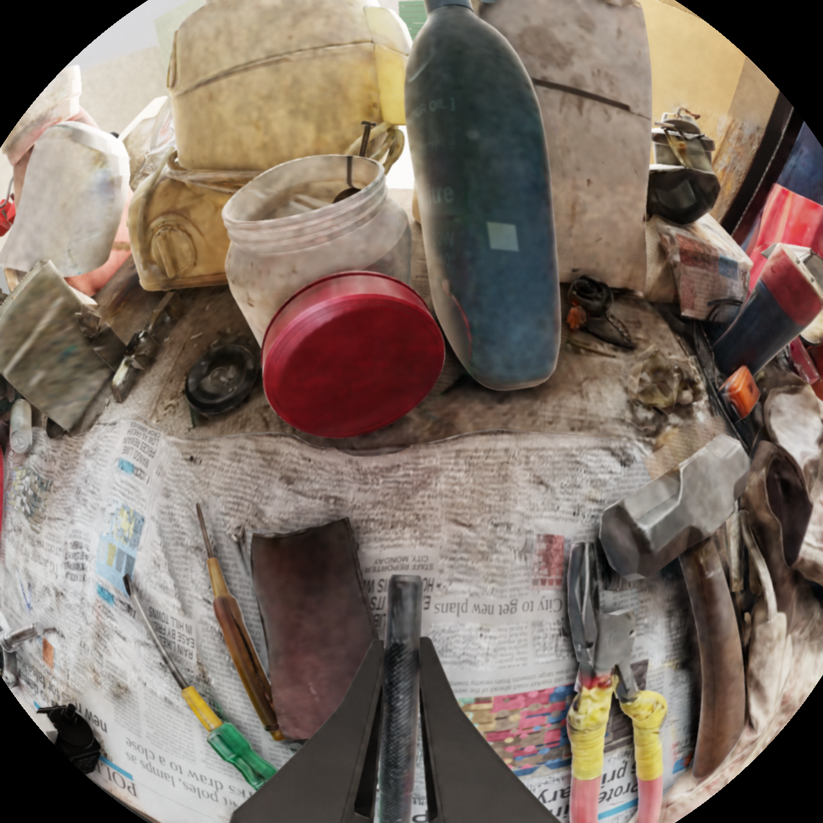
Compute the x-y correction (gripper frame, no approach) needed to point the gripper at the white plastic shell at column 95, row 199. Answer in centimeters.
Left by 25.9 centimetres; up by 22.4 centimetres.
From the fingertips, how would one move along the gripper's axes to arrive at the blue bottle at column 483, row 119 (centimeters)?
Right by 3.1 centimetres; up by 18.1 centimetres; forward by 5.9 centimetres.
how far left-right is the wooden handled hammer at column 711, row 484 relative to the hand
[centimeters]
Right by 15.0 centimetres.
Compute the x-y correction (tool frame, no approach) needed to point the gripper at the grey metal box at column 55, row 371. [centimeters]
Left by 25.6 centimetres; up by 8.6 centimetres.
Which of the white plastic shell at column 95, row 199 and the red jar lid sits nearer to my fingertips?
The red jar lid.
